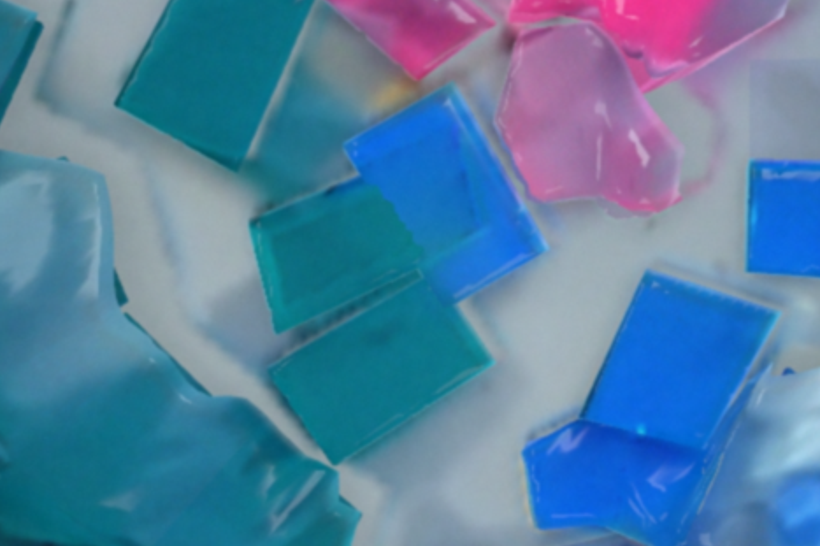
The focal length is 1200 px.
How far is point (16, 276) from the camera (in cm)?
36.3
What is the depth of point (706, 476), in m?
0.400
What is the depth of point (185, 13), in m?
0.389
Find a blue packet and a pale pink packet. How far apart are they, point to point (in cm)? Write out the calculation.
Blue packet: at (805, 178), depth ≈ 42.2 cm
Pale pink packet: at (594, 102), depth ≈ 40.5 cm
Gap in the image plane ≈ 7.9 cm
Depth gap = 42.2 - 40.5 = 1.7 cm
Total distance = sqrt(gap in the image plane^2 + depth gap^2) = sqrt(7.9^2 + 1.7^2) = 8.1 cm
